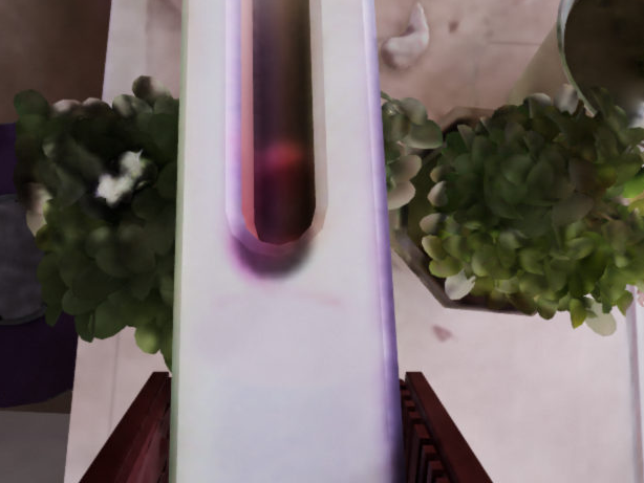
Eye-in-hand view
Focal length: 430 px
Distance (the small potted plant located at (x=536, y=221), the spot at (x=598, y=201)) = 5.0cm
camera-nearest of the small potted plant located at (x=536, y=221) and the spot at (x=227, y=459) = The spot at (x=227, y=459)
range to the spot at (x=598, y=201) = 33.8cm
